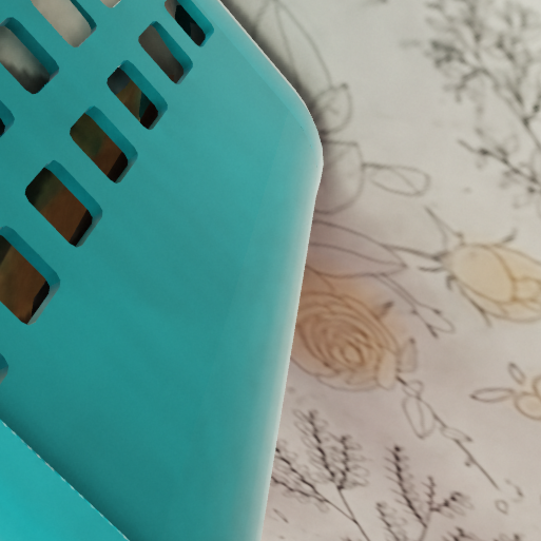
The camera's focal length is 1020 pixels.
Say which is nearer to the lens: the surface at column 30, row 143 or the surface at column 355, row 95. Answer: surface at column 30, row 143
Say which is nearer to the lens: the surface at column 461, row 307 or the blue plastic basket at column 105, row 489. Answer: blue plastic basket at column 105, row 489
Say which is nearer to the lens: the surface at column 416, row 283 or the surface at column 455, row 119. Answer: surface at column 455, row 119
